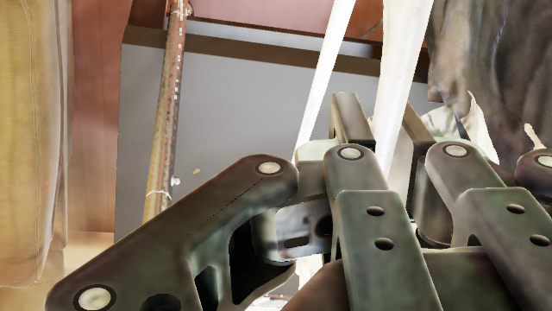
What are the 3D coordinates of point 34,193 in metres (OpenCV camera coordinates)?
(-0.390, 0.061, 0.949)

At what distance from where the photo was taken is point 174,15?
0.81m

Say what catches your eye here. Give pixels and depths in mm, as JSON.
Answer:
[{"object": "cream rope", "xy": [529, 129], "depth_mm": 707}, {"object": "clothes rack", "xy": [172, 86], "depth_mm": 688}, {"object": "white floral cloth", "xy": [475, 131], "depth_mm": 740}]

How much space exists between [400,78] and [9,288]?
1158 millimetres

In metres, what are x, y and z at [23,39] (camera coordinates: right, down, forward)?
(-0.331, -0.152, 0.770)

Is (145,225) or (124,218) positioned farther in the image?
(124,218)

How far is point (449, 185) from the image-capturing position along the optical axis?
117 millimetres

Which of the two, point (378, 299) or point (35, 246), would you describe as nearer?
point (378, 299)

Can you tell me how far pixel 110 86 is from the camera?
136.5cm

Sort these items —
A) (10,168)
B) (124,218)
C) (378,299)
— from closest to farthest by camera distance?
(378,299), (10,168), (124,218)

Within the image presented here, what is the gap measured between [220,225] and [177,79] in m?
0.62

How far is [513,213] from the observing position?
99 mm

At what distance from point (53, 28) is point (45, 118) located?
0.13 metres

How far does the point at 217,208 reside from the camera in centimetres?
10.8

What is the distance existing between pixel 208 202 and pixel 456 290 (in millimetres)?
47

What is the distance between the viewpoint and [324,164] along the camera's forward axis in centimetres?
12.6

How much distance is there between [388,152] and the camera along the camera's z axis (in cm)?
14.6

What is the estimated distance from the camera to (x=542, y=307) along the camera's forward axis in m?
0.08
